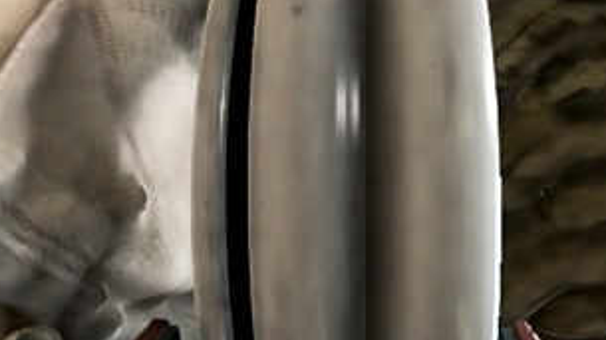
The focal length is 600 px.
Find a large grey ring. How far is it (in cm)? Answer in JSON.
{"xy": [370, 44], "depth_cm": 13.6}
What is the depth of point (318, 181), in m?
0.118
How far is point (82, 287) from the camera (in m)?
0.134
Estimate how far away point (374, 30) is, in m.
0.137
